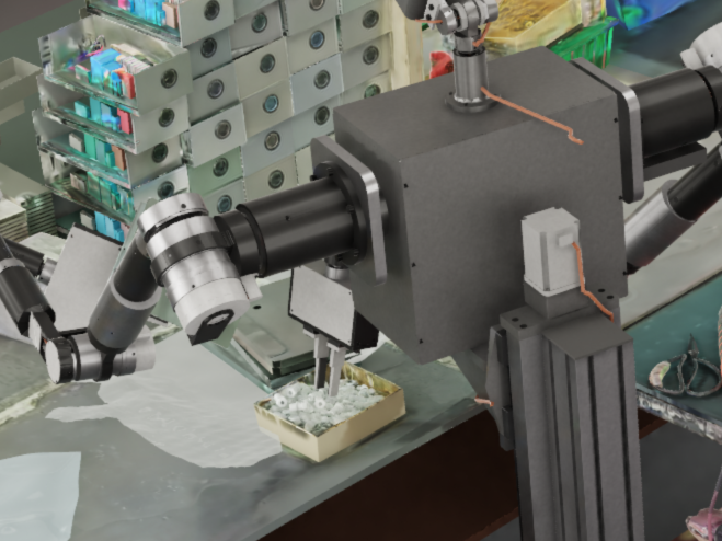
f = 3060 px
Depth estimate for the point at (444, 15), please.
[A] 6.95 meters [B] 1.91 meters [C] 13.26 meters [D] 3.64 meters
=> D
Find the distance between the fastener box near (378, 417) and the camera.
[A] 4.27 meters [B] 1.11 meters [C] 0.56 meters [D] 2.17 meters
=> A
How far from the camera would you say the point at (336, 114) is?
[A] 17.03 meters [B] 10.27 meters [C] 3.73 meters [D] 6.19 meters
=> C
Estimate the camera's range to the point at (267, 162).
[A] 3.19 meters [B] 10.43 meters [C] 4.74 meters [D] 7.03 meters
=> C
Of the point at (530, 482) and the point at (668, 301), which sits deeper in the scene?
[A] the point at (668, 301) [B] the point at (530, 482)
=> A
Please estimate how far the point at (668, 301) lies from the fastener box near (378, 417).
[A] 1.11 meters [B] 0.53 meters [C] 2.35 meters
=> B
